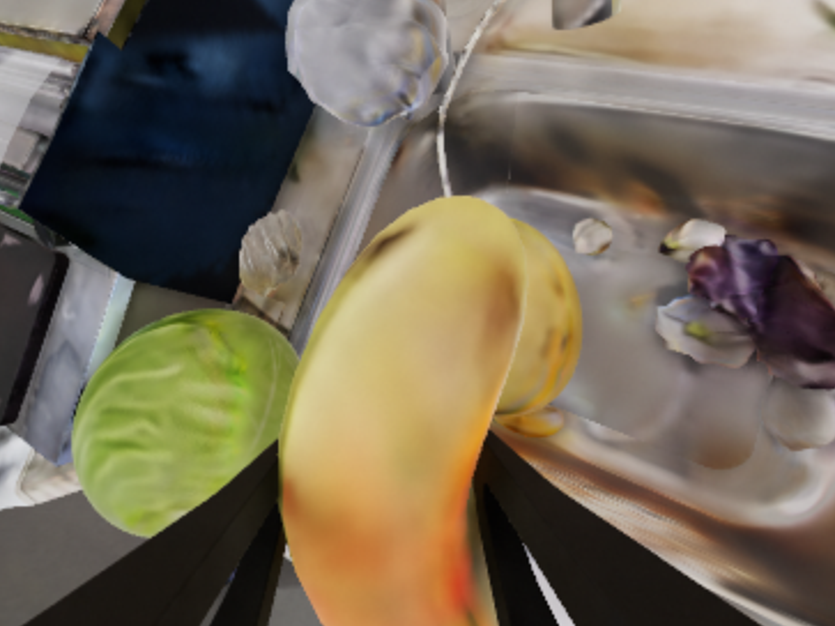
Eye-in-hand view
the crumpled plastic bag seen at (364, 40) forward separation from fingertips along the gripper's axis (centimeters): 20.2
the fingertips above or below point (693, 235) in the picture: below
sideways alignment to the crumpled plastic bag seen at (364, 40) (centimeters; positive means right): -1.4
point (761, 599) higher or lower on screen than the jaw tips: lower
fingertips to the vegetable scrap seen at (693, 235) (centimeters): 43.2
